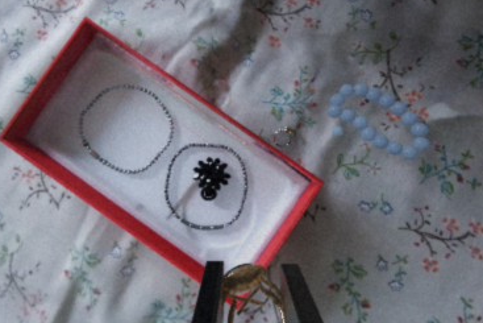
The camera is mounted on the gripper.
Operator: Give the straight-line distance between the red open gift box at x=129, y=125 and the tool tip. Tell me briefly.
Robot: 128 millimeters away.
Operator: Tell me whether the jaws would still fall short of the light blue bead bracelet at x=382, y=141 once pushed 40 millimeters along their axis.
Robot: Yes
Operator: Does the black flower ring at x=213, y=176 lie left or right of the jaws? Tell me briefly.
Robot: Left, I think.
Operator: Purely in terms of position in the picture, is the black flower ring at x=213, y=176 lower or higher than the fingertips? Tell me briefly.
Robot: In the picture, the black flower ring at x=213, y=176 appears higher than the fingertips.
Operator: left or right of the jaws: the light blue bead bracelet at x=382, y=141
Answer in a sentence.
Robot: I'm going with right.
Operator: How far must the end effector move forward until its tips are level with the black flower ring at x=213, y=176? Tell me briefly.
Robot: Around 61 millimeters forward.
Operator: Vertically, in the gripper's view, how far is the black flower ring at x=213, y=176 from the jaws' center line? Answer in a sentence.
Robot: That's 31 millimeters up, gripper frame.
